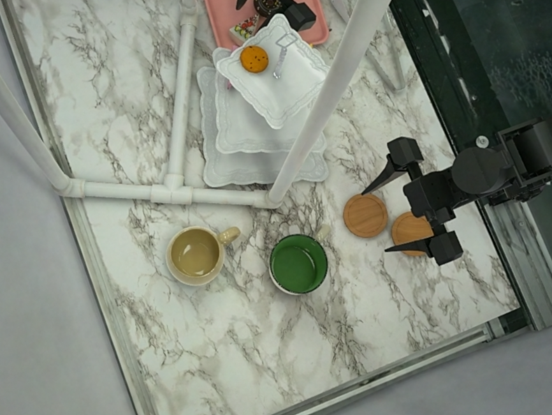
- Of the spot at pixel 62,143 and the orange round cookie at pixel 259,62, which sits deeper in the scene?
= spot at pixel 62,143
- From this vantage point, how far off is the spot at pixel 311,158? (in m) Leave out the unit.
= 1.25
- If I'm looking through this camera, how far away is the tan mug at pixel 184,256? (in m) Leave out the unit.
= 1.20
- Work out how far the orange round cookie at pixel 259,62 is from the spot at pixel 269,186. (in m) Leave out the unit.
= 0.30
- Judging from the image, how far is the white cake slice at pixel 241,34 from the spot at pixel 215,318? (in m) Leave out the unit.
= 0.54
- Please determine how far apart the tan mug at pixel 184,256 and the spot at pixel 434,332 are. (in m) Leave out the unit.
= 0.49
